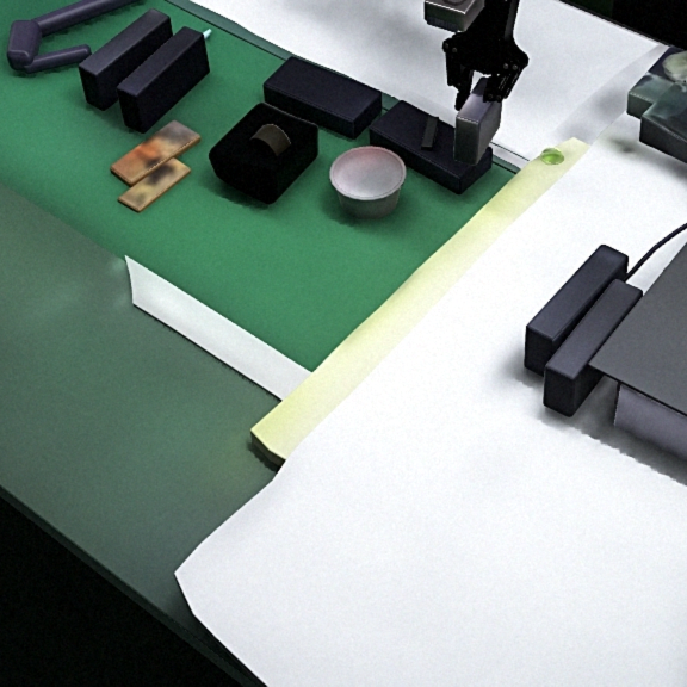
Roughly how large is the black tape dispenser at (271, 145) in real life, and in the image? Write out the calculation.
Physical span ≈ 11.2 cm
Edge pixels: (232, 187), (297, 118)
Apparent span = √((297 − 232)² + (187 − 118)²) = 95 px
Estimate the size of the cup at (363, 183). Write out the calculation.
Physical span ≈ 8.3 cm
Edge pixels: (338, 195), (405, 165)
Apparent span = √((405 − 338)² + (195 − 165)²) = 73 px
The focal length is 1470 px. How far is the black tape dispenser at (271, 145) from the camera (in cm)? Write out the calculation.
Distance from the camera = focal length × physical span ÷ apparent span = 1470 × 11.2 ÷ 95 = 173.3 cm
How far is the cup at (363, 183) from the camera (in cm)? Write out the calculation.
Distance from the camera = focal length × physical span ÷ apparent span = 1470 × 8.3 ÷ 73 = 167.1 cm
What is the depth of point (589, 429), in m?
1.413
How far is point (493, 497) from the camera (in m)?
1.372
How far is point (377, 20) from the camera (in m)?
1.893
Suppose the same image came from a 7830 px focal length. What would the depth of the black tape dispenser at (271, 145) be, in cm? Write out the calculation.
Distance from the camera = focal length × physical span ÷ apparent span = 7830 × 11.2 ÷ 95 = 923.1 cm
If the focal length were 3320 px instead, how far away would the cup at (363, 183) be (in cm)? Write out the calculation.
Distance from the camera = focal length × physical span ÷ apparent span = 3320 × 8.3 ÷ 73 = 377.5 cm
